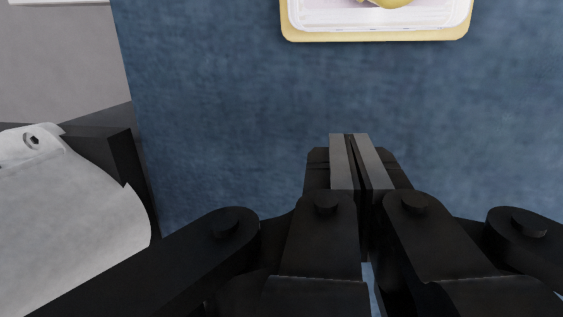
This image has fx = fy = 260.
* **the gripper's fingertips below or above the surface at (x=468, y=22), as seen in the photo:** below
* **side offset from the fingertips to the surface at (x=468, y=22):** right 7 centimeters
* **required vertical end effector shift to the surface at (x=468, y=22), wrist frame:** up 5 centimeters
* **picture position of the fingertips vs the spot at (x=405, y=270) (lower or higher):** higher
